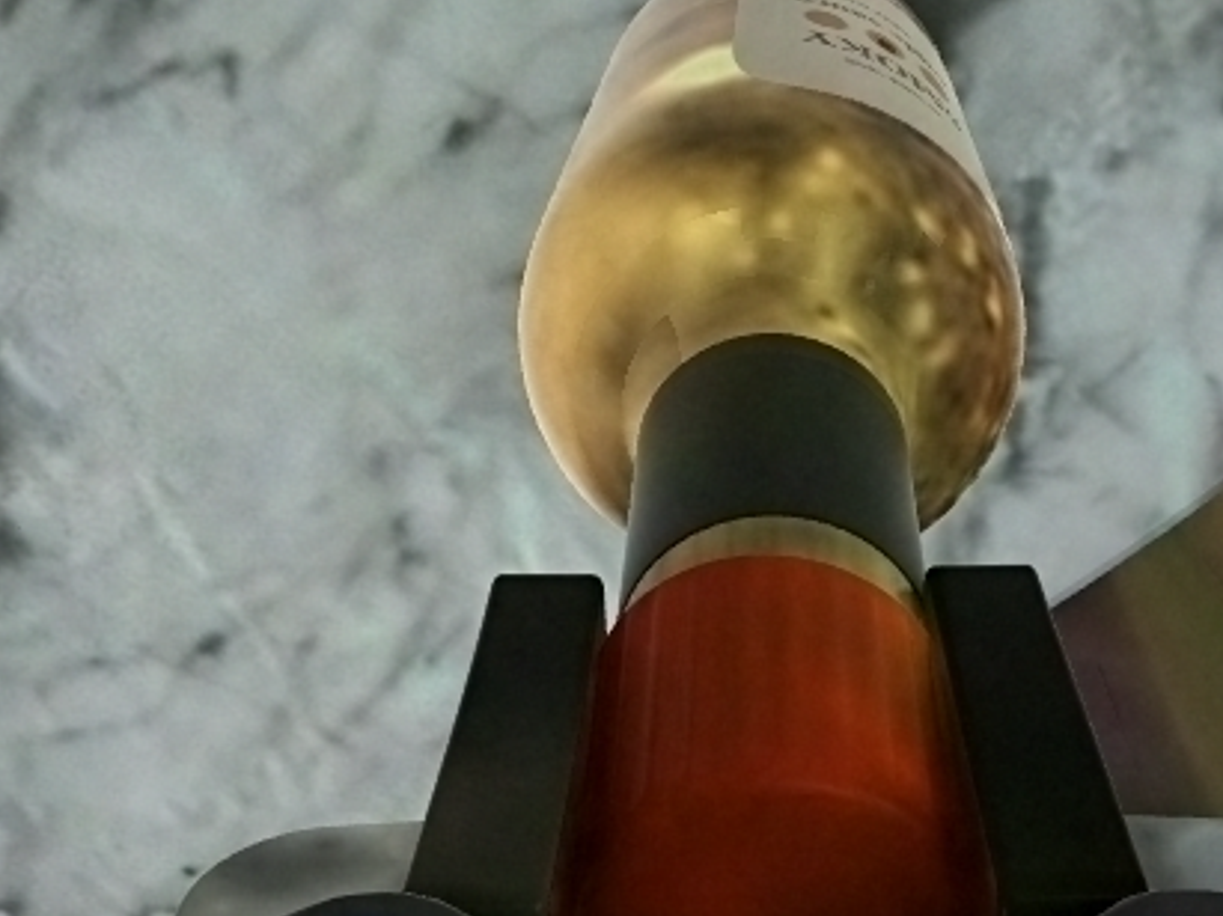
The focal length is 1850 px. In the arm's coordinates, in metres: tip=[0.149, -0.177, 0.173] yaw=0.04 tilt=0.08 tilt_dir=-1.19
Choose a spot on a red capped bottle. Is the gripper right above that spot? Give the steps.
Red capped bottle: pixel (754, 337)
Where the gripper would land: (721, 85)
Error right in the image ≈ 0.001 m
Error up in the image ≈ 0.013 m (measured parallel to the ground, though from here the point appears below the landing spot)
Image right, in the arm's axes = (cos(yaw), sin(yaw)) = (cos(0.04), sin(0.04)) = (0.999, 0.040)
Image up, in the arm's axes = (-sin(yaw), cos(yaw)) = (-0.040, 0.999)
Move = error right × image right + error up × image up = 0.001 × (0.999, 0.040) + 0.013 × (-0.040, 0.999) = (0.000, 0.013) m
Target = tip + move = (0.149, -0.177) + (0.000, 0.013) = (0.149, -0.164) m
Length of the move = √(0.000² + 0.013²) = 0.013 m
Lined up (within 0.02 m)? 0.013 < 0.02, so yes
